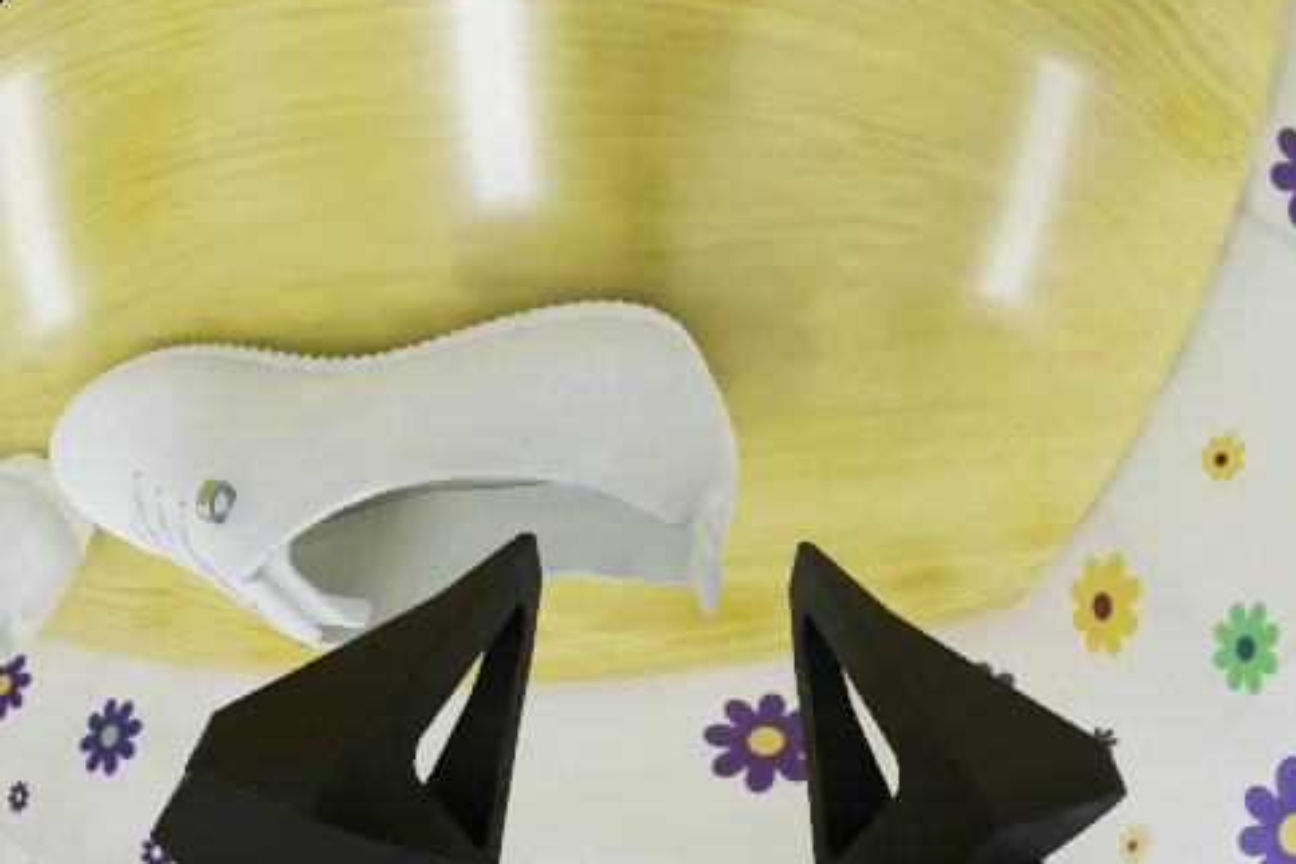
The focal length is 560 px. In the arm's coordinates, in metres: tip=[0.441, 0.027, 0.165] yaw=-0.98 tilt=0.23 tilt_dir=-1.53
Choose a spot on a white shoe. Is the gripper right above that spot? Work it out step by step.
White shoe: at (621, 478)
Where the gripper would land: (629, 390)
Gap right in the image ≈ -0.008 m
Gap up in the image ≈ 0.016 m (measured parallel to the ground, though from here the point appears below the landing spot)
Image right, in the arm's axes = (cos(yaw), sin(yaw)) = (cos(-0.98), sin(-0.98)) = (0.557, -0.830)
Image up, in the arm's axes = (-sin(yaw), cos(yaw)) = (0.830, 0.557)
Move = gap right × image right + gap up × image up = -0.008 × (0.557, -0.830) + 0.016 × (0.830, 0.557) = (0.009, 0.016) m
New position = tip + move = (0.441, 0.027) + (0.009, 0.016) = (0.450, 0.043) m
Distance to move = √(0.009² + 0.016²) = 0.018 m
Lined up (within 0.02 m)? 0.018 < 0.02, so yes
